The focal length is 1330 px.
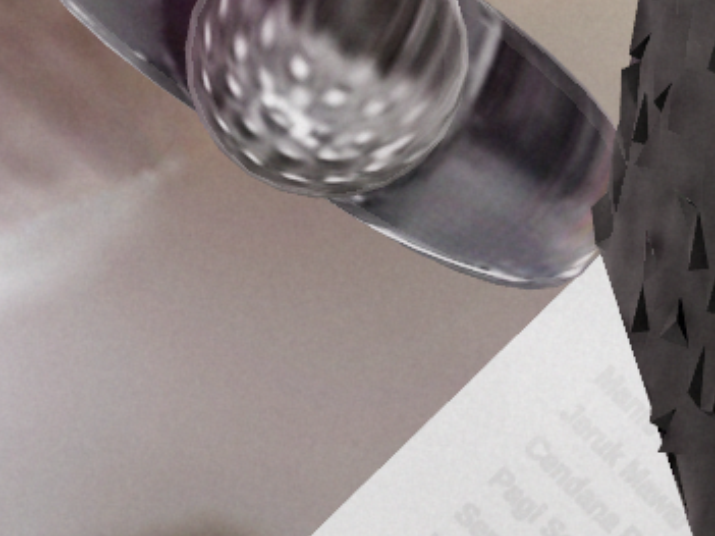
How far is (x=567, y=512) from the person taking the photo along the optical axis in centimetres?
22.9

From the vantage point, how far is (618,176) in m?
0.090

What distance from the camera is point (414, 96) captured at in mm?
110

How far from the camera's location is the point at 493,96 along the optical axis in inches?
5.13

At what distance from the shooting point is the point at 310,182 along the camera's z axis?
116 millimetres

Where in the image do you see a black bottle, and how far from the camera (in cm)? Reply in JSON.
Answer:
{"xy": [469, 180], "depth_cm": 13.1}

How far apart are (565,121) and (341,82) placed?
3.5cm

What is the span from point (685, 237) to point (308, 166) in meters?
0.045

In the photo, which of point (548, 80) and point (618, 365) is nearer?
point (548, 80)

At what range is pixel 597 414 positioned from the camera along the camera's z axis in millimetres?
226

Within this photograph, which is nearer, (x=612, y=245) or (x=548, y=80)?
(x=612, y=245)

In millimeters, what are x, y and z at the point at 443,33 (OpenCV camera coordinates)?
(7, -20, 113)

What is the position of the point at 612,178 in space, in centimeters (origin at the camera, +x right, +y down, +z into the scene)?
(1.7, -0.6, 9.1)

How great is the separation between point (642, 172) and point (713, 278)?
0.018 metres

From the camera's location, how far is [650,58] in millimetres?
83

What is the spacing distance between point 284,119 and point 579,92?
0.043m

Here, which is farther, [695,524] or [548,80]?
[548,80]

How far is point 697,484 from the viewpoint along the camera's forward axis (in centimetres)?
6.8
